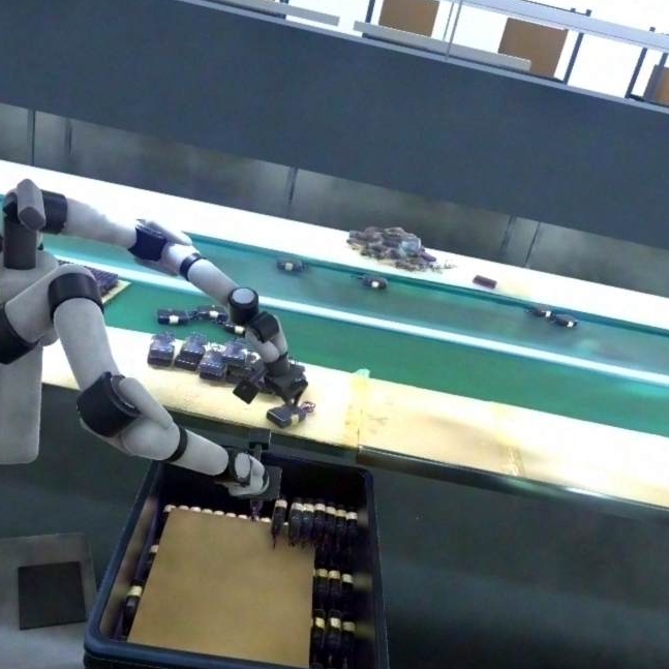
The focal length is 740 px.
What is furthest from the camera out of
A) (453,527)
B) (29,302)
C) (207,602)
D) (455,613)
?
(453,527)

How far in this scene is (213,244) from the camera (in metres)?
2.655

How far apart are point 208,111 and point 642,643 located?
2.085m

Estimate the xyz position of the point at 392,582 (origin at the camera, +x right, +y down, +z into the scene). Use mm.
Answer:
(186, 796, 2372)

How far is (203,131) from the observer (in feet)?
5.090

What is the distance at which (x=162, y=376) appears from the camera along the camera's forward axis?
1762 mm

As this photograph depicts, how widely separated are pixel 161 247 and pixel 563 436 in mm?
1111

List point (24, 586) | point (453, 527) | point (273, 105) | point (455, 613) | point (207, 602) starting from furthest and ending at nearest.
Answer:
point (453, 527) > point (455, 613) > point (24, 586) > point (273, 105) > point (207, 602)

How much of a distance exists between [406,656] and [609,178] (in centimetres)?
141.2

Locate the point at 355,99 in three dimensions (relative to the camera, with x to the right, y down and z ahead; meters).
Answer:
(0.042, -0.477, 1.517)

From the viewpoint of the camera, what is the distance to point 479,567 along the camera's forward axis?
99.68 inches

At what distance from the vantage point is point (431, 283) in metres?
2.772

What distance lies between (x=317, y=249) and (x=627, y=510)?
1525 mm

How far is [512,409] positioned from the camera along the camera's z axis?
1.998 m

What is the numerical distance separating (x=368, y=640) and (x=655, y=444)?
108.6 cm

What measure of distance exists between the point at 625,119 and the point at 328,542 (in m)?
1.076

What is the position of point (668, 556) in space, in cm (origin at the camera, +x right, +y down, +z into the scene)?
(126.6, 84.3, 282.2)

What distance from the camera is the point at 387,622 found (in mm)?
2214

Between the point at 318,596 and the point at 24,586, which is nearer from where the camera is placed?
the point at 318,596

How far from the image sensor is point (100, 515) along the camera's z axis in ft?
7.733

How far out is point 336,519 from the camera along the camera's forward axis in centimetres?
164.8

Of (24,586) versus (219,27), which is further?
(24,586)

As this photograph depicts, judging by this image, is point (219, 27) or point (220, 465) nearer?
point (220, 465)
